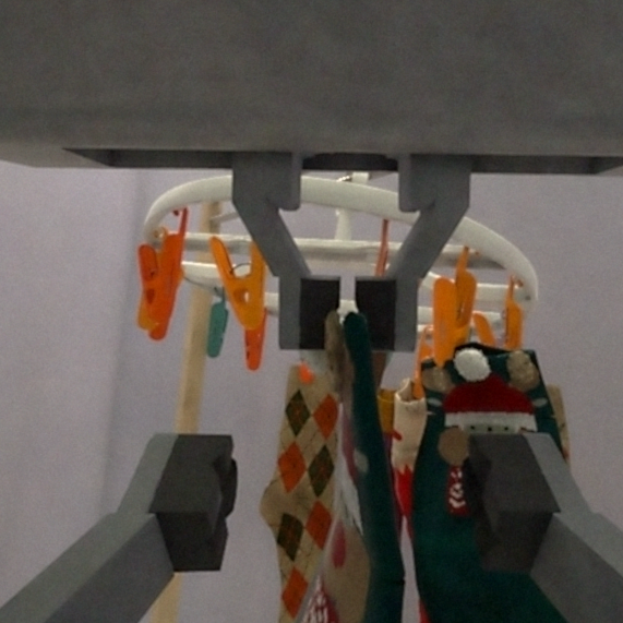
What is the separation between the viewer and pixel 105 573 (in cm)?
6.9

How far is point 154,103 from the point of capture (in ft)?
0.289

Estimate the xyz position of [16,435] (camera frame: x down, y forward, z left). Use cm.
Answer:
(15.5, 61.4, 38.2)

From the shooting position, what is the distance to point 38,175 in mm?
641

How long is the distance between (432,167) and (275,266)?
4.2cm

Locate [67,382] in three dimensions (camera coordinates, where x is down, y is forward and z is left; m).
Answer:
(0.097, 0.681, 0.359)

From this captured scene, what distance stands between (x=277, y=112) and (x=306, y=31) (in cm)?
1.8

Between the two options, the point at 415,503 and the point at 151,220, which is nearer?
the point at 415,503

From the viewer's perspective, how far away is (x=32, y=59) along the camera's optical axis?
0.089 m

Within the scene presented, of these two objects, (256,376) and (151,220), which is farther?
(256,376)

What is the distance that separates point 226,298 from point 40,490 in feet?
1.302

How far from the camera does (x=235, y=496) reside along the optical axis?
3.70 inches

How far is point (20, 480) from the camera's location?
24.33 inches

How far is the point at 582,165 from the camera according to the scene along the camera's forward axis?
0.360 feet

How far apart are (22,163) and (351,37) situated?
95 mm

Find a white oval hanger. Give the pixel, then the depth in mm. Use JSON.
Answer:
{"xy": [156, 264], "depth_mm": 314}

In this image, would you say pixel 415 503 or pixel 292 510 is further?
pixel 292 510

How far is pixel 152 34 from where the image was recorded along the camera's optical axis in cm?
8.6
